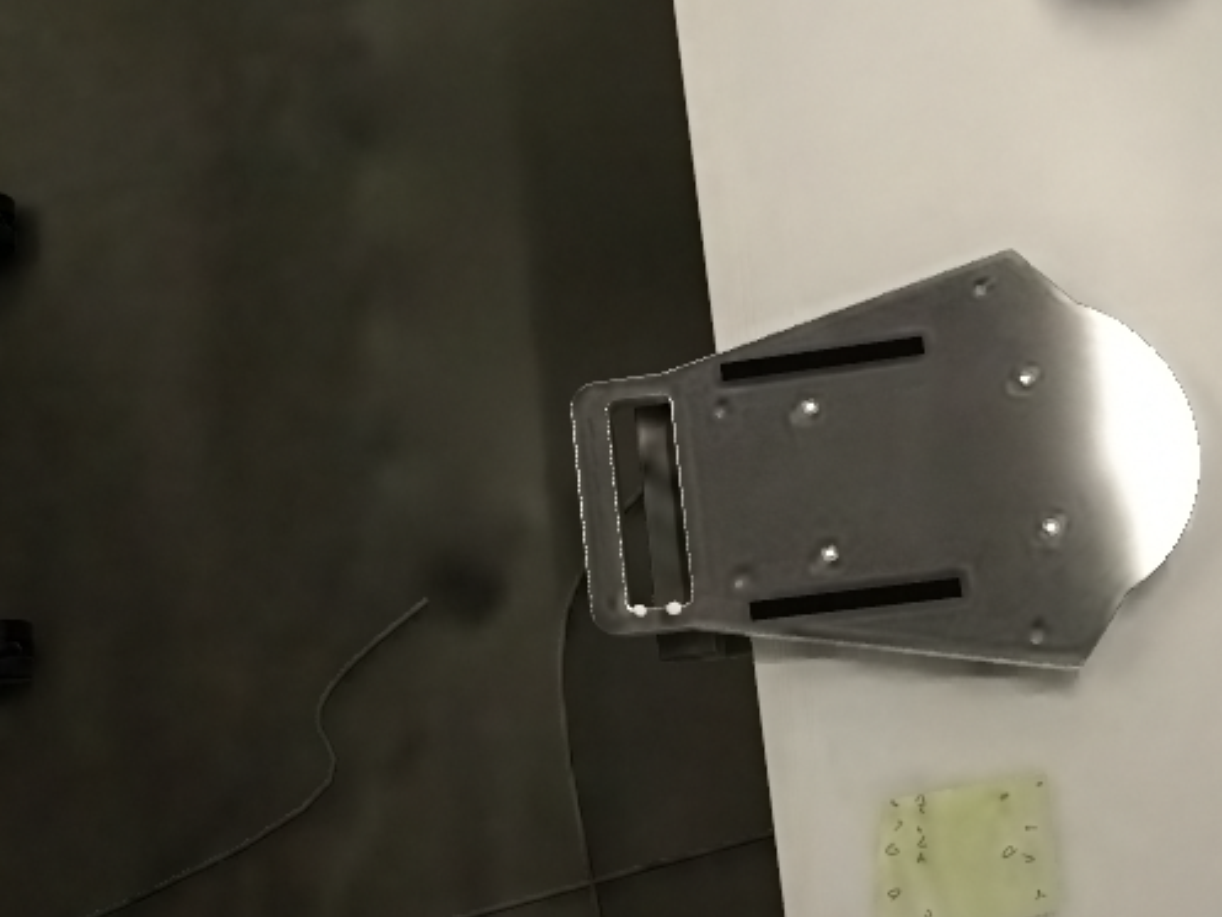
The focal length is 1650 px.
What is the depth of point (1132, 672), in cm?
73.4
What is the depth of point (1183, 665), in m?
0.73
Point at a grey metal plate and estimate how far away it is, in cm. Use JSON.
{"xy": [942, 441], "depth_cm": 75.0}
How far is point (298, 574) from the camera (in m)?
1.47
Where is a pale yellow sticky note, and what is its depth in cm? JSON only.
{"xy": [1006, 873], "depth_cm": 72.1}
